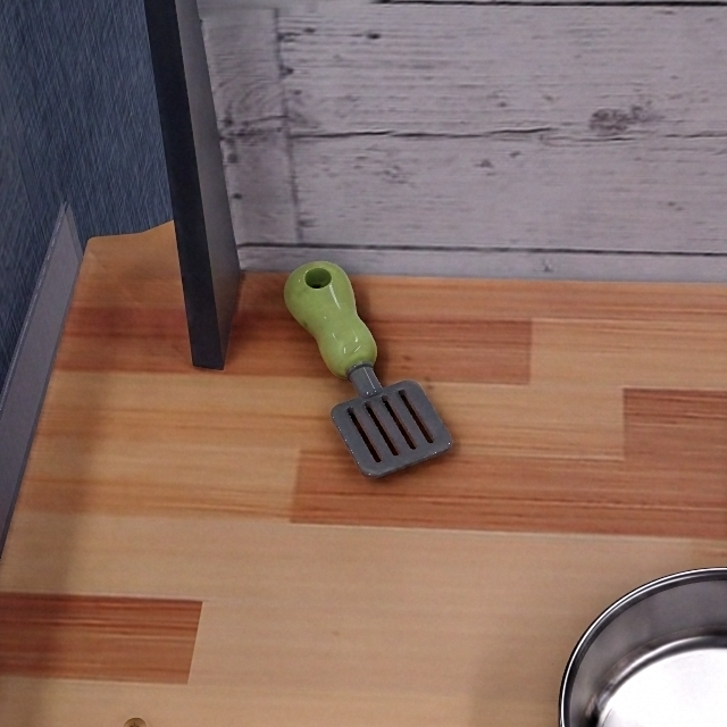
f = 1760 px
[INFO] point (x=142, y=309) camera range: 0.624 m
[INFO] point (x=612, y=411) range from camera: 0.579 m
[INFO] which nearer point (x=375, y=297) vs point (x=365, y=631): point (x=365, y=631)
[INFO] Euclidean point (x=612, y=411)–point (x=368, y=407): 0.081 m
